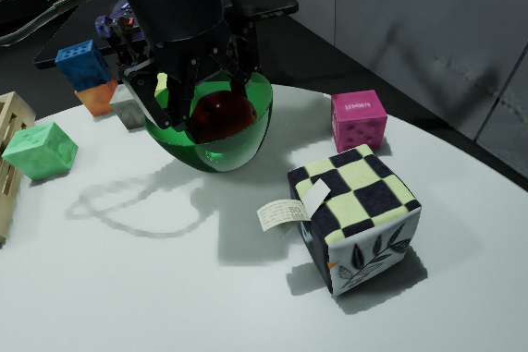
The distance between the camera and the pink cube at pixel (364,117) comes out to 11.8 inches.
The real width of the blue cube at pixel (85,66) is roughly 2.9 inches.
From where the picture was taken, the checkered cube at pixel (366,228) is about 7.2 inches away.
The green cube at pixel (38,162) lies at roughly 14.5 inches from the camera.
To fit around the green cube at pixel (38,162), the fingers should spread 3.6 inches.
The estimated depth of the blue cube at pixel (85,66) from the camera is 16.5 inches.
